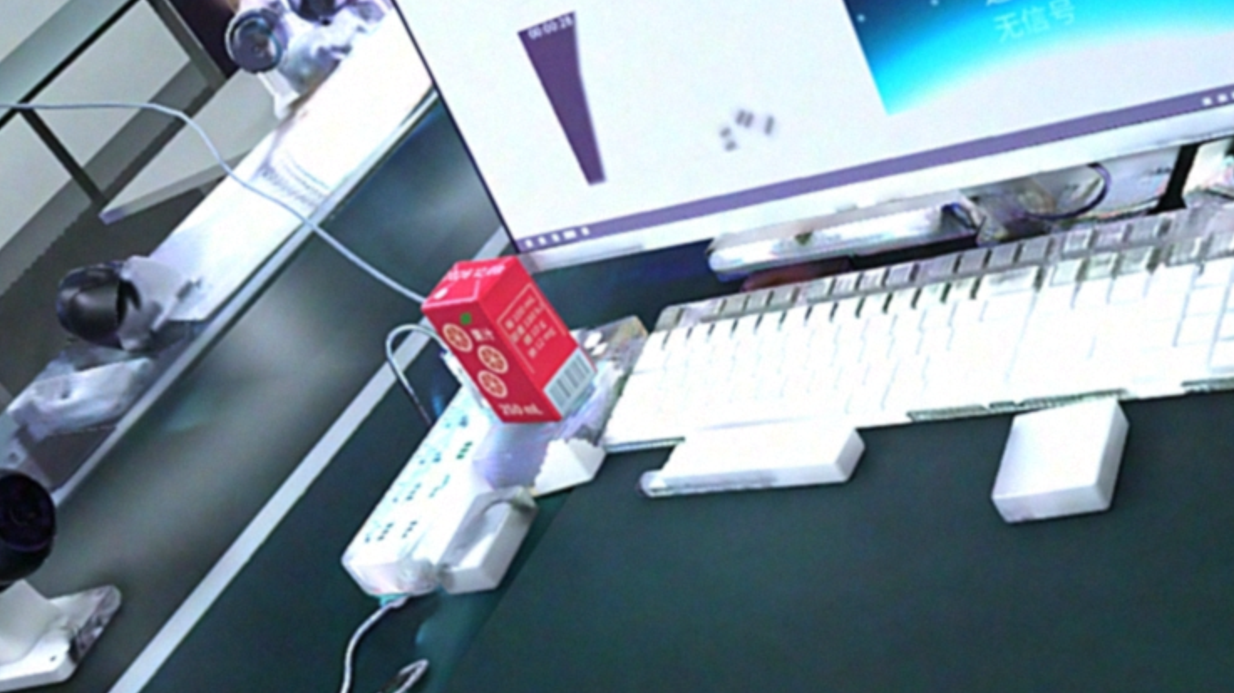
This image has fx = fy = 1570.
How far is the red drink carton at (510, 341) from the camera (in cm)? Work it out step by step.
Actual span ≈ 13.0 cm
Opposite edges: (455, 264), (563, 416)
Span in the image = sqrt((563 - 455)^2 + (416 - 264)^2) = 186 px
Depth = focal length * actual span / span in the image = 1570 * 13.0 / 186 = 109.7 cm
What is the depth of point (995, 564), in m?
0.78
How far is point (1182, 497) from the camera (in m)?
0.74
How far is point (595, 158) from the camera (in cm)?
99.1
